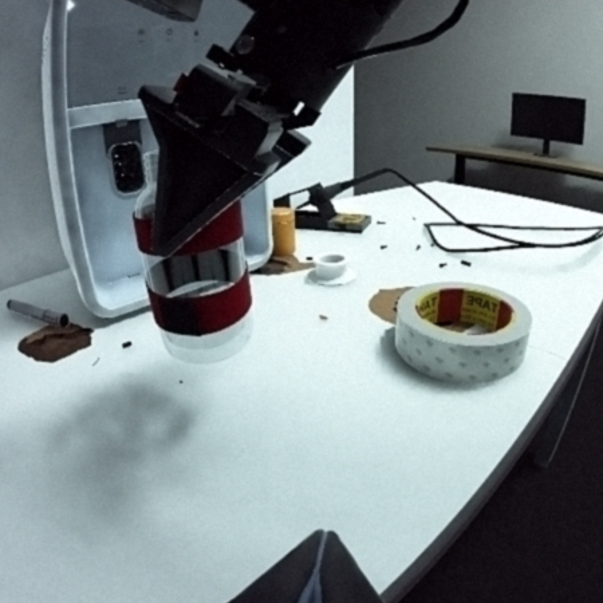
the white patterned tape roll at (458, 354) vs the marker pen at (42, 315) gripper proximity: the white patterned tape roll
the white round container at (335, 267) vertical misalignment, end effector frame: up by 2.5 in
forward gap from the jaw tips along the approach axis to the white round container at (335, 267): 15.1 in
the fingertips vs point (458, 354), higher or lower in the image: lower
